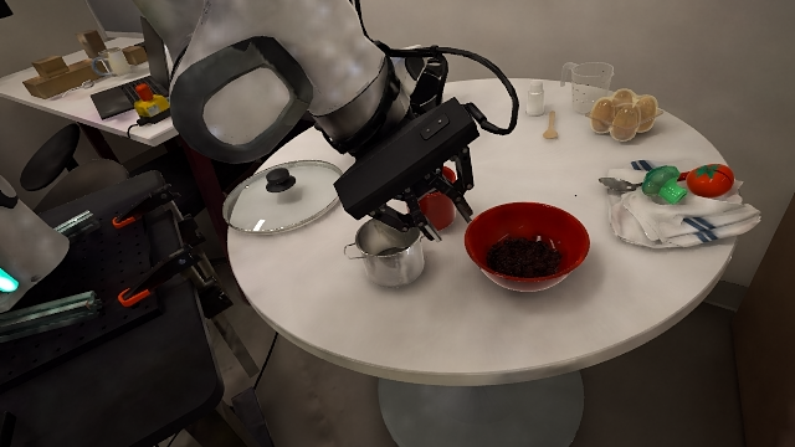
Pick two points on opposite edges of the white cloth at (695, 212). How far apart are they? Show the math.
Real size ≈ 19.9 cm
Edges: (610, 222), (751, 206)
Size in the image = √((751 - 610)² + (222 - 206)²) = 142 px
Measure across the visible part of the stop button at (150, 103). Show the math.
Real size ≈ 11.3 cm
Edges: (148, 85), (154, 123)
Size in the image = √((154 - 148)² + (123 - 85)²) = 38 px
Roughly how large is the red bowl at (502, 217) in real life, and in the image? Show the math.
Real size ≈ 15.9 cm
Edges: (464, 247), (590, 247)
Size in the image = 590 - 464 = 126 px
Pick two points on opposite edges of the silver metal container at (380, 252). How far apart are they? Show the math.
Real size ≈ 11.6 cm
Edges: (345, 246), (423, 261)
Size in the image = √((423 - 345)² + (261 - 246)²) = 79 px
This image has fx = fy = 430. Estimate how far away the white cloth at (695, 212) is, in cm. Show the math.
Depth = focal length × real size / size in the image = 430 × 19.9 / 142 = 60.3 cm
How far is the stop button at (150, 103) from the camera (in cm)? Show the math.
Depth = focal length × real size / size in the image = 430 × 11.3 / 38 = 127.9 cm
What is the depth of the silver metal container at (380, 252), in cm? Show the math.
Depth = focal length × real size / size in the image = 430 × 11.6 / 79 = 63.1 cm
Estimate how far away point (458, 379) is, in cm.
51.1
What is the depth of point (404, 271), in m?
0.611
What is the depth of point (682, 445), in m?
1.092
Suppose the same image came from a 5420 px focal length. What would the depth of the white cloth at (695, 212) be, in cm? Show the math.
Depth = focal length × real size / size in the image = 5420 × 19.9 / 142 = 759.6 cm
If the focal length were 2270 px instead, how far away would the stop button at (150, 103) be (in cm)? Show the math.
Depth = focal length × real size / size in the image = 2270 × 11.3 / 38 = 675.0 cm
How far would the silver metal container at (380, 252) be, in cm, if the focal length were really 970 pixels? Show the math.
Depth = focal length × real size / size in the image = 970 × 11.6 / 79 = 142.4 cm
